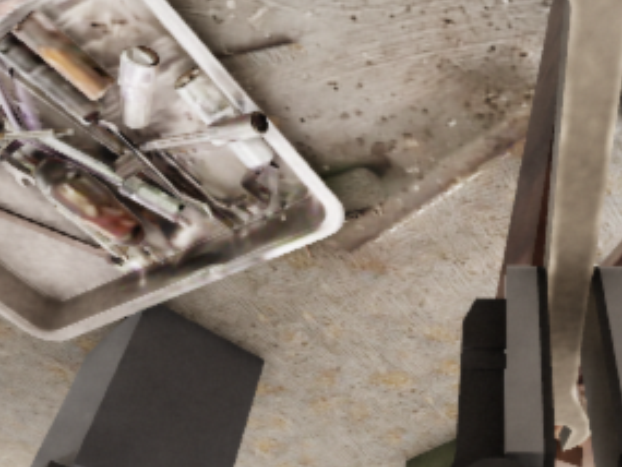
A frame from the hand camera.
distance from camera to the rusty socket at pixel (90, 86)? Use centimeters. 62.8 cm
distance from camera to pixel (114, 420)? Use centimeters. 74.4 cm
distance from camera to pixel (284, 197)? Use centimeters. 70.2 cm
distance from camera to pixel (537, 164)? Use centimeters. 32.6 cm
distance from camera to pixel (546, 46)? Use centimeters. 43.6 cm
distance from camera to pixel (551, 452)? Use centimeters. 9.6 cm
